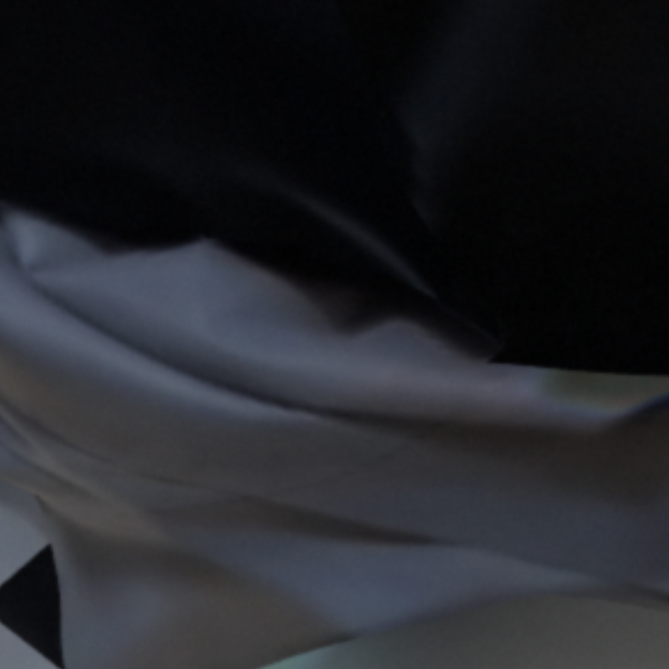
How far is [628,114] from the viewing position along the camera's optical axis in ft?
1.683

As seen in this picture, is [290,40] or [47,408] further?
[47,408]

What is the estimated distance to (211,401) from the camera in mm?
590

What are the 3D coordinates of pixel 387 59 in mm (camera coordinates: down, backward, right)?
(-70, -492, 14)

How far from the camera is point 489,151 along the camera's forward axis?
0.505 metres

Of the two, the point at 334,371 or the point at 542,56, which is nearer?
the point at 542,56

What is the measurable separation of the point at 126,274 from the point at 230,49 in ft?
0.251

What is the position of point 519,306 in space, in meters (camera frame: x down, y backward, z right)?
(-0.007, -0.518, 0.050)

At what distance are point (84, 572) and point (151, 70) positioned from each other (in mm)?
260

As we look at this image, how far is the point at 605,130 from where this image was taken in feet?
1.684

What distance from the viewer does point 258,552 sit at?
679mm

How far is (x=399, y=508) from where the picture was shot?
62.3 cm

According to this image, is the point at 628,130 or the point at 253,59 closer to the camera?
the point at 628,130

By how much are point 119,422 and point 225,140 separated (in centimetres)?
9.9

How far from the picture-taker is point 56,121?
59.1 centimetres

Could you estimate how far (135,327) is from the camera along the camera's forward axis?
59.1 cm

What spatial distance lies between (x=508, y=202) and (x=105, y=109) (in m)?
0.141

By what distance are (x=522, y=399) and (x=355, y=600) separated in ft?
0.478

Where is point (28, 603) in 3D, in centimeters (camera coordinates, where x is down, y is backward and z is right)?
(12.0, -86.6, -13.6)

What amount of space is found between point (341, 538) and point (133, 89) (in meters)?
0.171

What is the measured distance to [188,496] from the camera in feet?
2.137

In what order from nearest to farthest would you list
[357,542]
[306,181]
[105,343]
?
[306,181] < [105,343] < [357,542]

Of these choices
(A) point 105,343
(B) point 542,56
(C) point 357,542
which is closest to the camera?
(B) point 542,56
